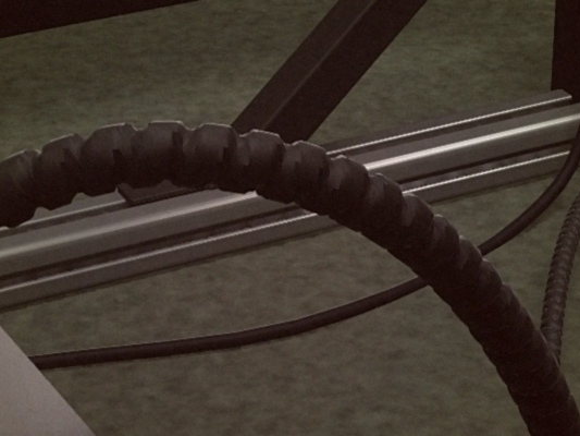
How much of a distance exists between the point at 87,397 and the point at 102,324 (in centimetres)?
8.5

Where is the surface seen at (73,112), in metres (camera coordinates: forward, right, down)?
(1.732, -0.165, -0.080)

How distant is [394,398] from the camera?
138.3 cm

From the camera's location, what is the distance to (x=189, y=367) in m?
1.42

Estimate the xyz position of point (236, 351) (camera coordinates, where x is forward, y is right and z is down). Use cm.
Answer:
(143.1, -3.3, 8.4)

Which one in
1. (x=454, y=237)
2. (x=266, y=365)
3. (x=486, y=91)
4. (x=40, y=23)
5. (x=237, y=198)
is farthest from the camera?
(x=486, y=91)

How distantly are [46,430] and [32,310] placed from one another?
1191 millimetres

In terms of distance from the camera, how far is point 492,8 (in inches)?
74.86

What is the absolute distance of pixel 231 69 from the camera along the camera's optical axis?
179.9 cm

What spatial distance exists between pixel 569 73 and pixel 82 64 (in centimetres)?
40.2

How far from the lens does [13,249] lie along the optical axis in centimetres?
145.9

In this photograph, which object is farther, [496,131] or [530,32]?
[530,32]

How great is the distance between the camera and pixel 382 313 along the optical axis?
1.47 metres

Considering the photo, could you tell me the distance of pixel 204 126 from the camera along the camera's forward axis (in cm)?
48.9

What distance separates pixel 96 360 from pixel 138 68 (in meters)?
0.44

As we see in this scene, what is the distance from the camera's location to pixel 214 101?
1747 millimetres

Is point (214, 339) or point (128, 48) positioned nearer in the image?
point (214, 339)

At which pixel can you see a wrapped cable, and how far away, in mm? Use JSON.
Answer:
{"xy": [119, 148], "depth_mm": 484}
